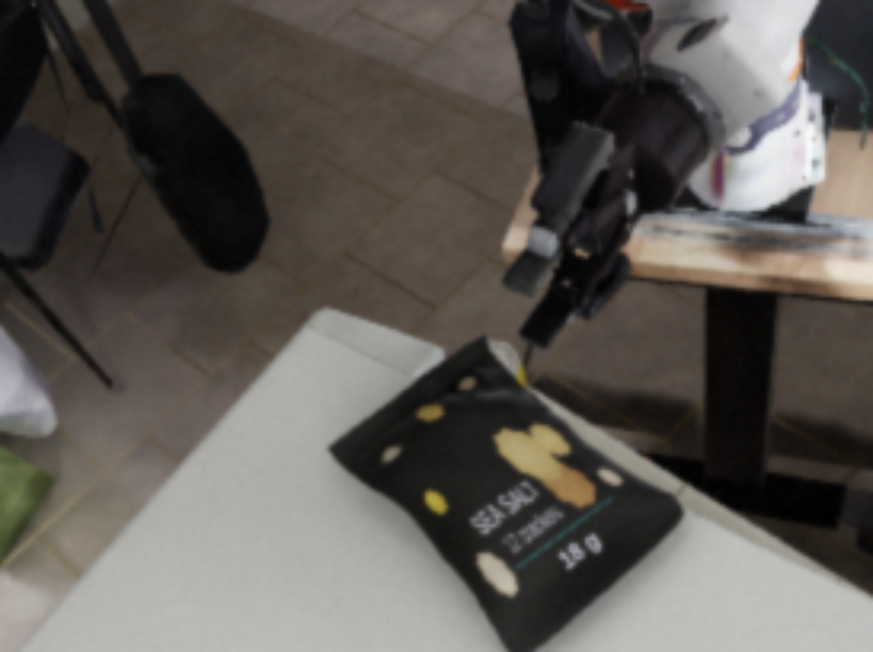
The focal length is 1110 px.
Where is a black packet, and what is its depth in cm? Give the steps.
Location: (494, 487)
Edges: (435, 548), (572, 425)
Size in the image = √((572 - 435)² + (548 - 425)²) = 184 px
Physical size ≈ 10.9 cm
Distance from the camera = focal length × physical size / size in the image = 1110 × 10.9 / 184 = 65.8 cm
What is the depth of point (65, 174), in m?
2.233
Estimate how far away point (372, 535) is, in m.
0.665
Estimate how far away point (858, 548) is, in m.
1.880
